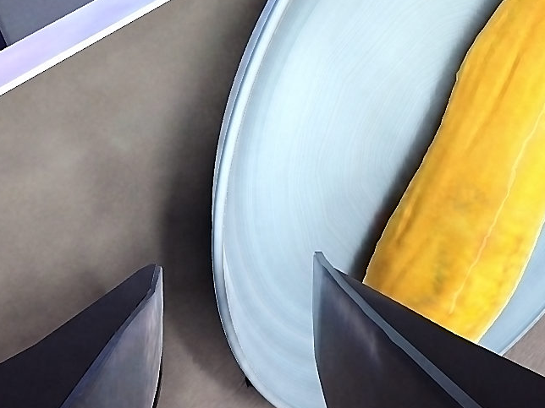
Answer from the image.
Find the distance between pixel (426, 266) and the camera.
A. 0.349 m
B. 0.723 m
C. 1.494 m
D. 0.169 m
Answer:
D
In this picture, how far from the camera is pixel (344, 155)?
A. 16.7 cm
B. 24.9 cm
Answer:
A
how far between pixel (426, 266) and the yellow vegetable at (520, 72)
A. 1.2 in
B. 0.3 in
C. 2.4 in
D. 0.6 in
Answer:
C
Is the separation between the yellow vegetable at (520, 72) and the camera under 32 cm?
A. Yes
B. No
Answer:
A
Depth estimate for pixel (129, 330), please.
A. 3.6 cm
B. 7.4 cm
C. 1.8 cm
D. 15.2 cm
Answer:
B
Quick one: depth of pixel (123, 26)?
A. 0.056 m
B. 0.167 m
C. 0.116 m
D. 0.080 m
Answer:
C
